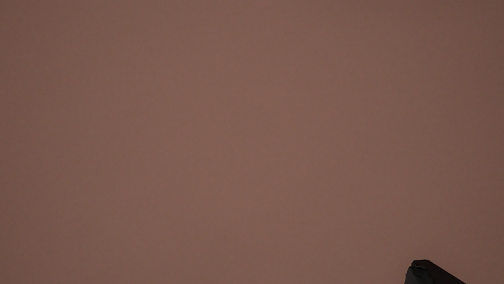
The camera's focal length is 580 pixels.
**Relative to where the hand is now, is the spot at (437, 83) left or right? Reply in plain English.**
Compared with the jaws, the spot at (437, 83) is off to the right.

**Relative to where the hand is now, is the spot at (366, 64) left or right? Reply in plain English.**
Compared with the jaws, the spot at (366, 64) is off to the right.

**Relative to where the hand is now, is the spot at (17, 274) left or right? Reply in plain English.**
Compared with the jaws, the spot at (17, 274) is off to the left.

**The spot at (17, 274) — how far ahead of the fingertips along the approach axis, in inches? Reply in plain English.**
Along the tool axis, the spot at (17, 274) sits beyond the tool tip by 1.9 inches.

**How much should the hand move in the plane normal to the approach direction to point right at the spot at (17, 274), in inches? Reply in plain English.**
The alignment correction needed for the spot at (17, 274) in the end effector's frame is 2.3 inches left and 1.4 inches down.

